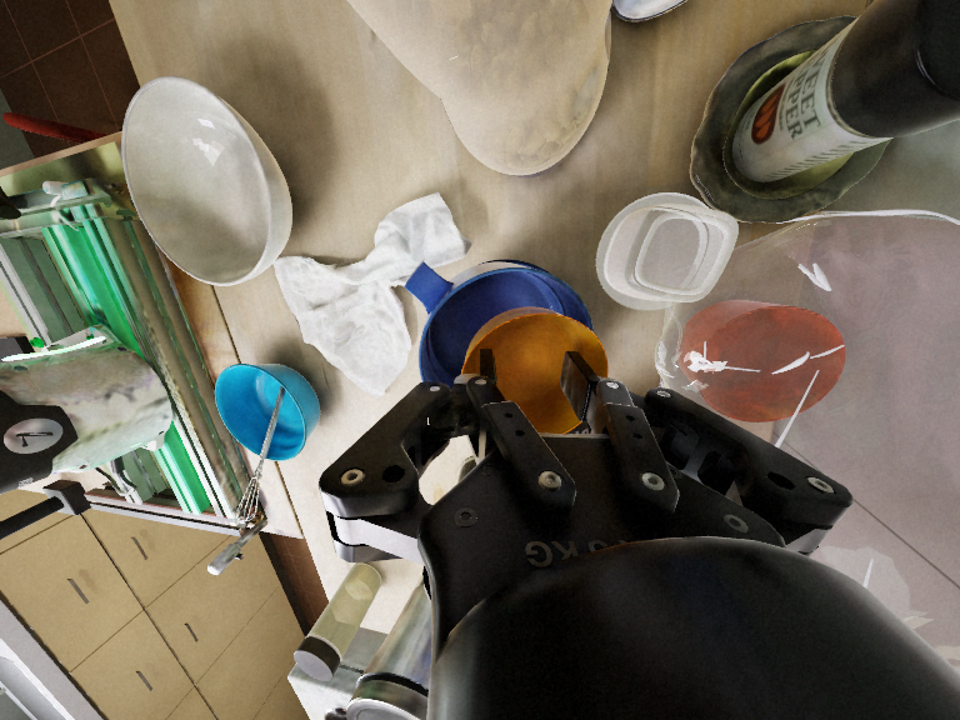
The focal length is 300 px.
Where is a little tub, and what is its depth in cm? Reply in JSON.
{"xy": [650, 231], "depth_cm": 16.0}
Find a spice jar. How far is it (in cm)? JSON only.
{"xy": [329, 629], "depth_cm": 34.7}
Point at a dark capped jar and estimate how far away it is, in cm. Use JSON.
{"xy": [776, 134], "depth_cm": 14.0}
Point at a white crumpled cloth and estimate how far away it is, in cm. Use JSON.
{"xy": [338, 309], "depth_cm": 29.0}
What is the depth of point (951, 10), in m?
0.080
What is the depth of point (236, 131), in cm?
24.3
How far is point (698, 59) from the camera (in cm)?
18.0
